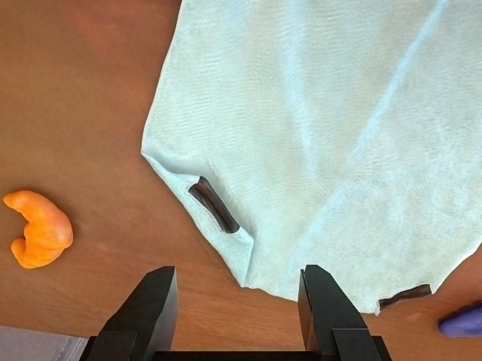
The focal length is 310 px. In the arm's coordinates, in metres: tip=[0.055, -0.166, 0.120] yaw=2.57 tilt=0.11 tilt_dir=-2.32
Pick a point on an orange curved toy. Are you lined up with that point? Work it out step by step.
Orange curved toy: pixel (45, 229)
Going straight down, the gripper lands at: (236, 187)
Error right in the image ≈ -0.140 m
Error up in the image ≈ -0.025 m
Image right, in the arm's axes = (cos(yaw), sin(yaw)) = (cos(2.57), sin(2.57)) = (-0.841, 0.541)
Image up, in the arm's axes = (-sin(yaw), cos(yaw)) = (-0.541, -0.841)
Move = error right × image right + error up × image up = -0.140 × (-0.841, 0.541) + (-0.025) × (-0.541, -0.841) = (0.131, -0.055) m
New position = tip + move = (0.055, -0.166) + (0.131, -0.055) = (0.186, -0.221) m
Distance to move = √(0.131² + (-0.055)²) = 0.142 m
Lined up (within 0.02 m)? 0.142 ≥ 0.02, so no
